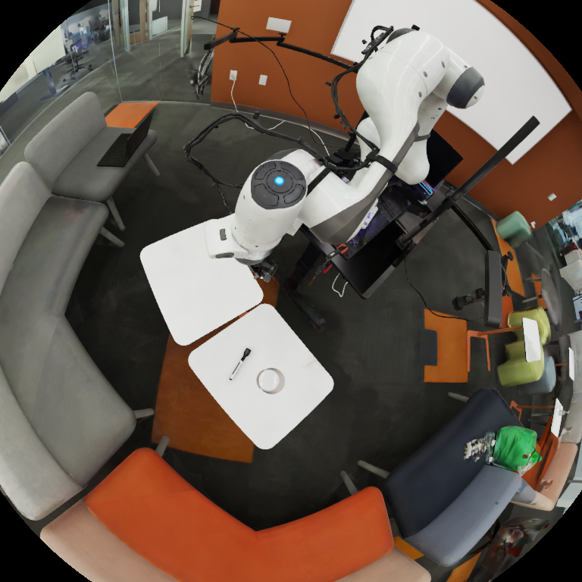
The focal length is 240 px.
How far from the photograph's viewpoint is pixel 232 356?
77.0 cm

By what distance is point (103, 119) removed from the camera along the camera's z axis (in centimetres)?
111.2

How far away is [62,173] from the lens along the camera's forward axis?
3.185ft

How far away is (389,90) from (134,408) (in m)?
1.677

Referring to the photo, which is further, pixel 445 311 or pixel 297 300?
pixel 445 311

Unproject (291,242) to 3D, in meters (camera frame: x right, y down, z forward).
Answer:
(0.003, -0.342, 1.706)

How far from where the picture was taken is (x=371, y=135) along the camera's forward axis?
56.4 centimetres

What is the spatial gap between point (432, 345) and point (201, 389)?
1.733 meters

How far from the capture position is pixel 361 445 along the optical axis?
1.342m

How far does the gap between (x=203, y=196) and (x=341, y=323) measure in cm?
136.8

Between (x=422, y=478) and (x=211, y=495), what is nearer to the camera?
(x=422, y=478)

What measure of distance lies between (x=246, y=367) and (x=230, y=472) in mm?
907

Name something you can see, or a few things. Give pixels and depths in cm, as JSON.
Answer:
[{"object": "glass cup", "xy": [271, 377], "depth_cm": 77.5}, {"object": "table", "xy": [262, 330], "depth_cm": 82.5}, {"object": "laptop", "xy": [119, 150], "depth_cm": 110.4}]

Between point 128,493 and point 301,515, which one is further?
point 301,515

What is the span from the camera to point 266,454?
1.207 m

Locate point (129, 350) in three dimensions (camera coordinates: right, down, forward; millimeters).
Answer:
(-968, 358, 1210)

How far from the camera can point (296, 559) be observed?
0.639 metres

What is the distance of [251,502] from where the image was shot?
1.068m
